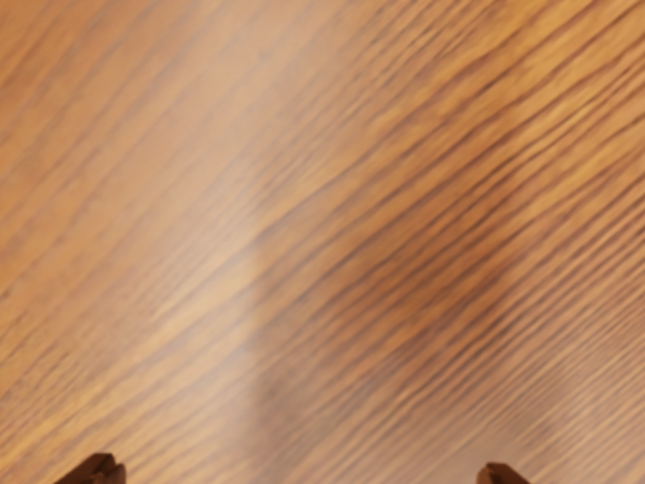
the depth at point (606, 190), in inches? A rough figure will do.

about 8 in

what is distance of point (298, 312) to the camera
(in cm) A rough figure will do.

about 22 cm

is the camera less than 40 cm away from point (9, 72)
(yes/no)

yes

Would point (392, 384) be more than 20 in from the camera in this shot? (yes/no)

no

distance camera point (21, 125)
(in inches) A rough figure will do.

about 8 in

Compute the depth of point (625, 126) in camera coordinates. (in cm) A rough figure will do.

about 21 cm

